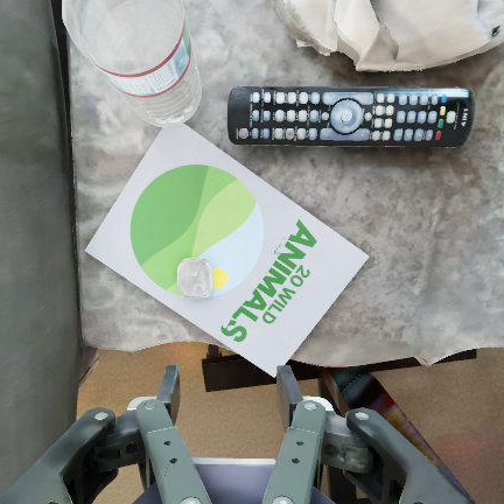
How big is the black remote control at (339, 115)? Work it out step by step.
True size ≈ 20.5 cm
Edges: (226, 115), (474, 117)
Apparent size = √((474 − 226)² + (117 − 115)²) = 248 px
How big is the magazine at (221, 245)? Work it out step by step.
True size ≈ 22.8 cm
Edges: (127, 182), (324, 314)
Apparent size = √((324 − 127)² + (314 − 182)²) = 237 px
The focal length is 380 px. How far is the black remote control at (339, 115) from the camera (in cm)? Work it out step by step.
Depth = focal length × true size ÷ apparent size = 380 × 20.5 ÷ 248 = 31.4 cm
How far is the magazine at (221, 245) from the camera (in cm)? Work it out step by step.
Depth = focal length × true size ÷ apparent size = 380 × 22.8 ÷ 237 = 36.6 cm
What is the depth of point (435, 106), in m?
0.306
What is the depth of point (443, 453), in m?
1.037
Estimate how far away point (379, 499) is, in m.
0.134
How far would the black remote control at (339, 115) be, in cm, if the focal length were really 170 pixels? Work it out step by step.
Depth = focal length × true size ÷ apparent size = 170 × 20.5 ÷ 248 = 14.1 cm
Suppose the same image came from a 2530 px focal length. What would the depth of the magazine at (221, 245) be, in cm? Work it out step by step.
Depth = focal length × true size ÷ apparent size = 2530 × 22.8 ÷ 237 = 243.4 cm
